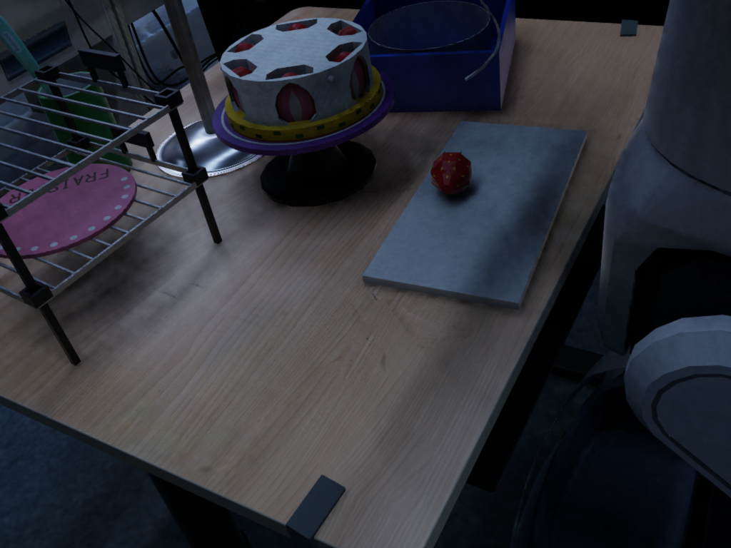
Question: Please compare the pistachio sponge @ [297, 131] and the cake stand @ [351, 169] and say which is nearer to the camera.
Answer: The pistachio sponge is nearer.

Question: Which one's further back, the rack @ [36, 299] or the surface at [61, 325]?
Answer: That would be the surface at [61, 325].

Question: Looking at this photo, what's the depth of the board @ [497, 230]? (in cm) No need to be exact.
Answer: Close to 64 cm.

